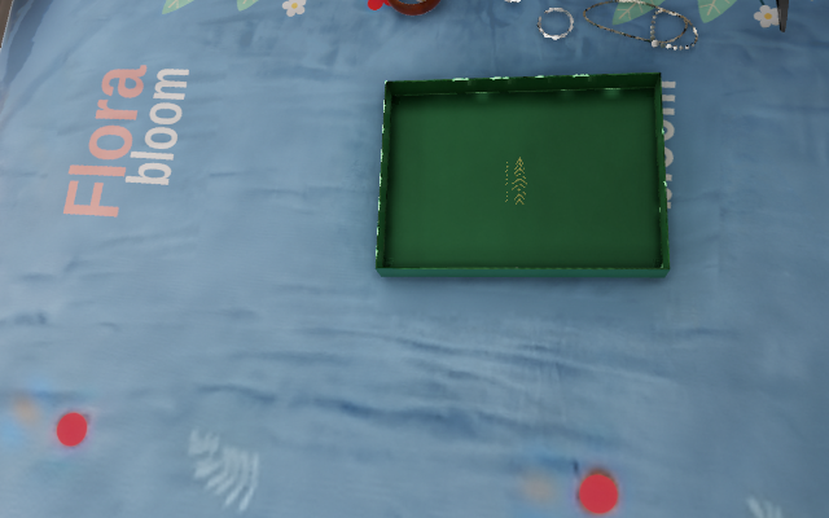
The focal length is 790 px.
### How wide is the green box tray?
It's about 31.4 cm across.

### If you stretched a string from the amber bangle at (404, 9) straight to the green box tray at (547, 205), how long would it be?
About 29.4 cm apart.

